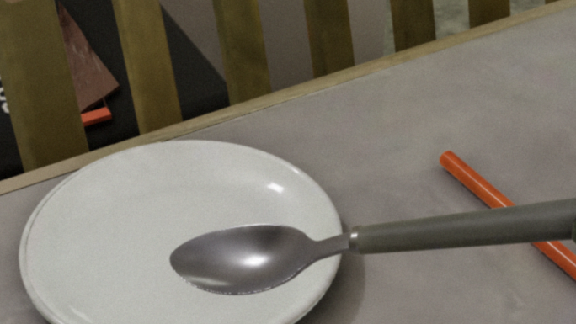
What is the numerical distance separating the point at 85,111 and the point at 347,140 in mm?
573

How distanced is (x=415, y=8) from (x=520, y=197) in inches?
9.38

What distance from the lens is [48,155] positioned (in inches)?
28.31

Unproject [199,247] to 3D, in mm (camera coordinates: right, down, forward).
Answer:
(-31, 30, 474)

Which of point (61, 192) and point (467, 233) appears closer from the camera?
point (467, 233)

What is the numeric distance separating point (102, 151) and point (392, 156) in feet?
0.47

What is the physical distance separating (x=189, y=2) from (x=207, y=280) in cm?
123.4

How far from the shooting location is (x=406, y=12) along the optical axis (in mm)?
832

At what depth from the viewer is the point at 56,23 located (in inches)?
27.62

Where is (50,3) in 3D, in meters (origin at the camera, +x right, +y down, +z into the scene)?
(-0.123, -0.082, 0.696)

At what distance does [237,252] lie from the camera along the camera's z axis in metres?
0.47

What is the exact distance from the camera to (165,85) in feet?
2.49

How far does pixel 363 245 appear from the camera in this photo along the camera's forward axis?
1.434 ft

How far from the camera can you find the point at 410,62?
2.346 feet

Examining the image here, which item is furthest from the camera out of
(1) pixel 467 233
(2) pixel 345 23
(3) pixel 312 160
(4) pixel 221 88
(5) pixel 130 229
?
(4) pixel 221 88

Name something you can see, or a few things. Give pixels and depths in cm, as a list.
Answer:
- spoon [253, 252]: 47.0 cm

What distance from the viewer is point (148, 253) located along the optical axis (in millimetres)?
592

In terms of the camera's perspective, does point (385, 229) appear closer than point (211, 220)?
Yes
